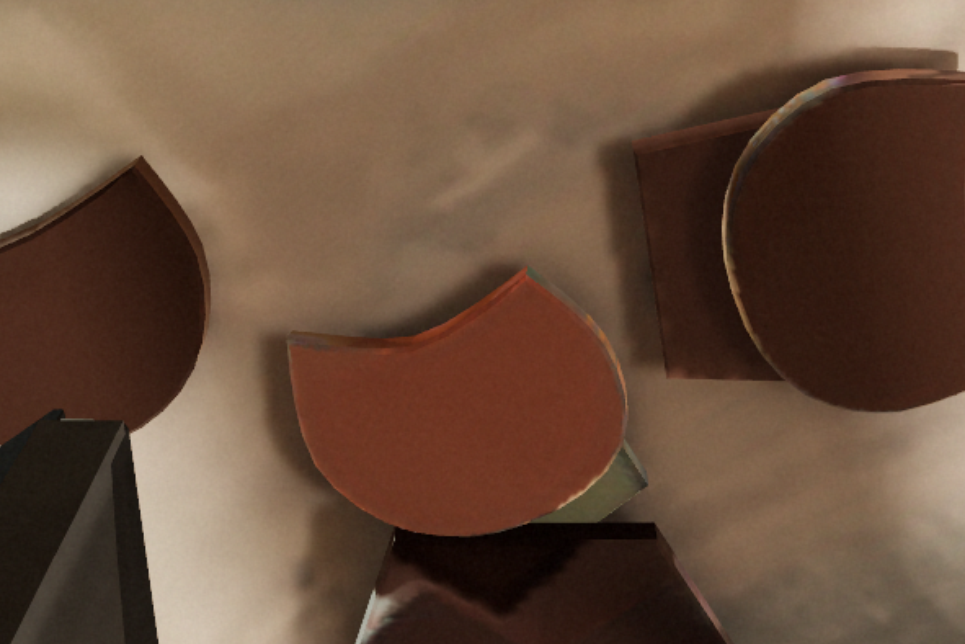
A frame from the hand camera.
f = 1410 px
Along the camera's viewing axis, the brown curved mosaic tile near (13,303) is 18.7 cm out.
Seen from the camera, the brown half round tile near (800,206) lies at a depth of 17.8 cm.
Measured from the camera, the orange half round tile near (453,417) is 19.1 cm away.
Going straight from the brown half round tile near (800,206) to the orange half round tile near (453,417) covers 5.5 cm.
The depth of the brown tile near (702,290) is 18.7 cm.
